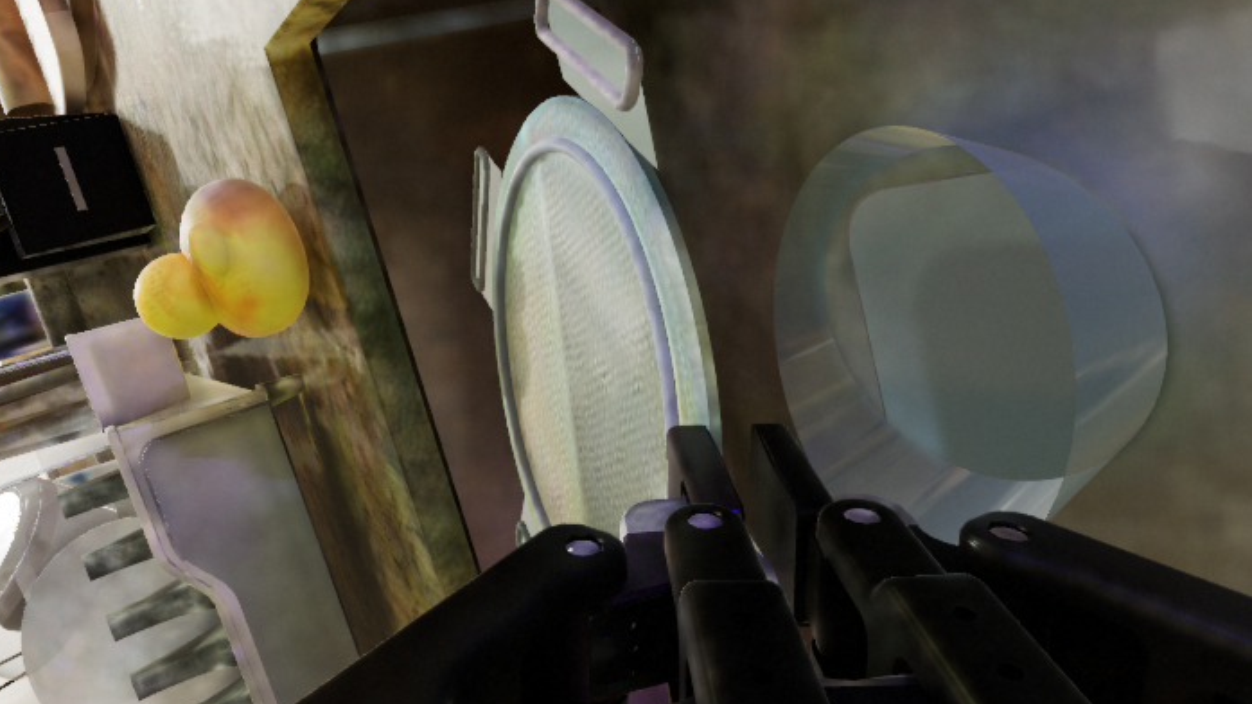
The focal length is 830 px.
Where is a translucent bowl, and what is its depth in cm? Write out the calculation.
Position in the image: (1008, 331)
Endpoints: (778, 258), (1145, 419)
Apparent size = √((1145 - 778)² + (419 - 258)²) = 401 px
True size ≈ 13.3 cm
Distance from the camera = focal length · true size / apparent size = 830 · 13.3 / 401 = 27.5 cm
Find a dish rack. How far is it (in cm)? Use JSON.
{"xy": [227, 437], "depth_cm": 40.0}
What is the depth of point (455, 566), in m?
0.345
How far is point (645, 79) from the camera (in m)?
0.377
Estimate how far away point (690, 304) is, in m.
0.162
